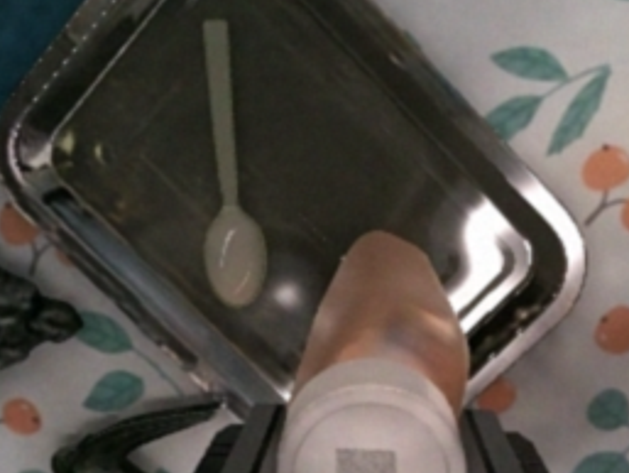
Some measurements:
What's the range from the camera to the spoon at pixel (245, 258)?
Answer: 342 mm
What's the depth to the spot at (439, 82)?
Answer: 311 mm
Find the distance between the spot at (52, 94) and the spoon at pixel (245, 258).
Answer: 119 mm
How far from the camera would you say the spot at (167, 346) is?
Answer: 338 mm
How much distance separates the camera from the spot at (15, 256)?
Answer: 355 mm
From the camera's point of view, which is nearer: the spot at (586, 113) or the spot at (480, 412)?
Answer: the spot at (480, 412)
